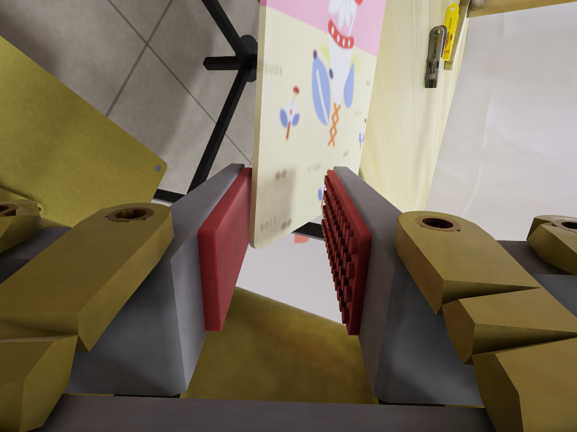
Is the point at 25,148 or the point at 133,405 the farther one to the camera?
the point at 25,148

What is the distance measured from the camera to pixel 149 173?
23.27 inches

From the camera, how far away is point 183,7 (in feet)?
3.067

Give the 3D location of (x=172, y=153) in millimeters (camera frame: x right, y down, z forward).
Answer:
(-359, -193, 995)

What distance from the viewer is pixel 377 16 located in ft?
0.471

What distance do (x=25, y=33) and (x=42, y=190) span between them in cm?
40.4

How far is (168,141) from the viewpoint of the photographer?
0.972 meters

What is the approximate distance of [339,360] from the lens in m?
0.089

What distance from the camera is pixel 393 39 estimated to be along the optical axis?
19.3 cm

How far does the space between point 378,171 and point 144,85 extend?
33.36 inches

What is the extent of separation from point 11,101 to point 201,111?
0.703 meters

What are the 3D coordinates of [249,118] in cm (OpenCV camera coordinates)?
(-15.8, -39.4, 130.9)

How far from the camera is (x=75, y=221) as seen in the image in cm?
49.0

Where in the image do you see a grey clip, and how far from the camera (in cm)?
(437, 46), 30.5 cm

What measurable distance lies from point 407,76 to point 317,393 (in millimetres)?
244

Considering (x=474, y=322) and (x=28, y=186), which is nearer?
(x=474, y=322)

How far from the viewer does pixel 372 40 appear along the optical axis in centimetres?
14.5

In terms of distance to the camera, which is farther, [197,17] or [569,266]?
[197,17]
